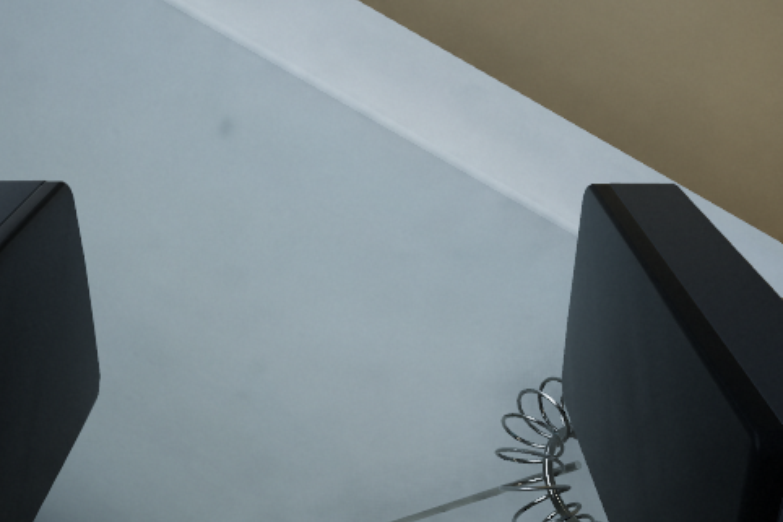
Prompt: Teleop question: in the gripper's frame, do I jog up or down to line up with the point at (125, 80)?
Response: Down

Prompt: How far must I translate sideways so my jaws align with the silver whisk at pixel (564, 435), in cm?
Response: Right 4.8cm

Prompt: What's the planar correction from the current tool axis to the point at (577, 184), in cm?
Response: Right 5.0cm; down 3.2cm

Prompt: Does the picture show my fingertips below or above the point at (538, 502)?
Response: Above

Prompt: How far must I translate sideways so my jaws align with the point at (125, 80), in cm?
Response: Left 5.2cm

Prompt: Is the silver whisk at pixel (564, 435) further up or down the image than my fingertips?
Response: Down

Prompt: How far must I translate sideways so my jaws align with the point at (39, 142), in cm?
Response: Left 8.1cm

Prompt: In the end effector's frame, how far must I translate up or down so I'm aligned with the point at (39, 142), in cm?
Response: Down 3.3cm

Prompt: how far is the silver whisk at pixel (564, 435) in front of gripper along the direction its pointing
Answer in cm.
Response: Around 8.8cm

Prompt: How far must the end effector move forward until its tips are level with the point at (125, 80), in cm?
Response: Around 12.2cm

